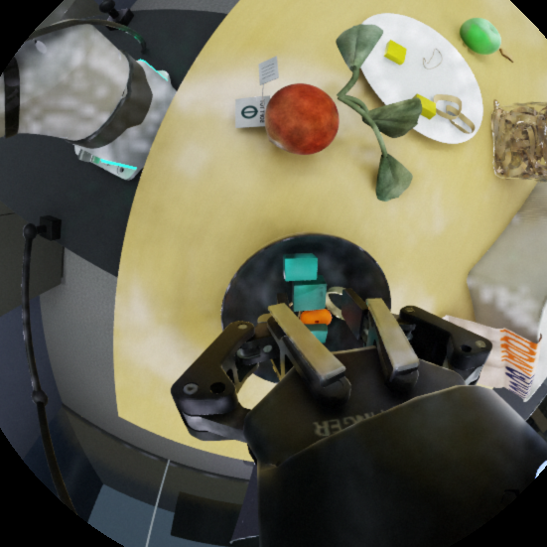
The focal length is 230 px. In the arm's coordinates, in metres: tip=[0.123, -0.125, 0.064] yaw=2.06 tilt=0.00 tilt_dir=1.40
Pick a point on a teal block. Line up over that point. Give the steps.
Teal block: pixel (302, 266)
Spot straight below the gripper: (301, 273)
Offset right in the image: about 0.002 m
Offset up in the image: about 0.007 m
Image right, in the arm's axes = (cos(yaw), sin(yaw)) = (cos(2.06), sin(2.06)) = (-0.470, 0.883)
Image up, in the arm's axes = (-sin(yaw), cos(yaw)) = (-0.883, -0.470)
Move = offset right * image right + offset up * image up = 0.002 * (-0.470, 0.883) + 0.007 * (-0.883, -0.470) = (-0.007, -0.002) m
New position = tip + move = (0.123, -0.125) + (-0.007, -0.002) = (0.116, -0.127) m
Length of the move = sqrt((-0.007)^2 + (-0.002)^2) = 0.007 m
Lined up to begin with (within 0.02 m)? 0.007 < 0.02, so yes
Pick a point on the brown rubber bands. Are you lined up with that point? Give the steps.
Brown rubber bands: pixel (441, 97)
Spot straight below the gripper: (301, 273)
Offset right in the image: about 0.217 m
Offset up in the image: about 0.233 m
Image right, in the arm's axes = (cos(yaw), sin(yaw)) = (cos(2.06), sin(2.06)) = (-0.470, 0.883)
Image up, in the arm's axes = (-sin(yaw), cos(yaw)) = (-0.883, -0.470)
Move = offset right * image right + offset up * image up = 0.217 * (-0.470, 0.883) + 0.233 * (-0.883, -0.470) = (-0.308, 0.082) m
New position = tip + move = (0.123, -0.125) + (-0.308, 0.082) = (-0.185, -0.043) m
Length of the move = sqrt((-0.308)^2 + 0.082^2) = 0.319 m
Lined up (within 0.02 m)? 0.319 >= 0.02, so no
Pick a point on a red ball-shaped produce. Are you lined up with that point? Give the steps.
Red ball-shaped produce: pixel (288, 123)
Spot straight below the gripper: (301, 273)
Offset right in the image: about -0.012 m
Offset up in the image: about 0.140 m
Image right, in the arm's axes = (cos(yaw), sin(yaw)) = (cos(2.06), sin(2.06)) = (-0.470, 0.883)
Image up, in the arm's axes = (-sin(yaw), cos(yaw)) = (-0.883, -0.470)
Move = offset right * image right + offset up * image up = -0.012 * (-0.470, 0.883) + 0.140 * (-0.883, -0.470) = (-0.118, -0.076) m
New position = tip + move = (0.123, -0.125) + (-0.118, -0.076) = (0.005, -0.201) m
Length of the move = sqrt((-0.118)^2 + (-0.076)^2) = 0.140 m
Lined up (within 0.02 m)? 0.140 >= 0.02, so no
